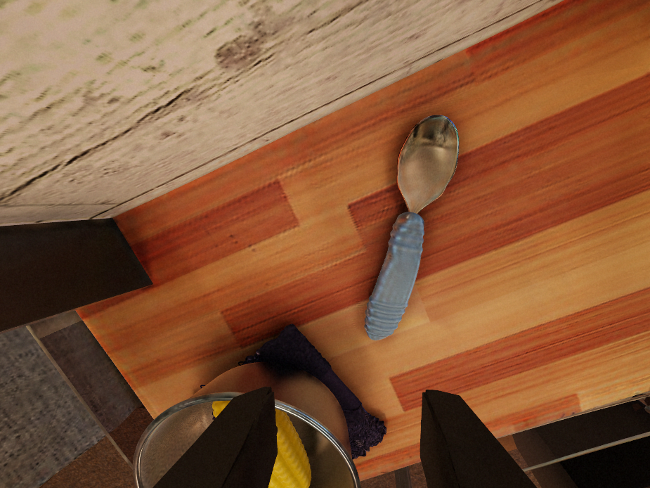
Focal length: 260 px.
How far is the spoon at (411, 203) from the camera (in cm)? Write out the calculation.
Physical size ≈ 12.5 cm
Opposite edges: (366, 332), (443, 116)
Apparent size = √((443 - 366)² + (332 - 116)²) = 229 px
Depth = focal length · physical size / apparent size = 260 · 12.5 / 229 = 14.2 cm
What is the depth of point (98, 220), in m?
0.144
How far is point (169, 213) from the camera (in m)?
0.152
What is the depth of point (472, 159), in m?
0.142
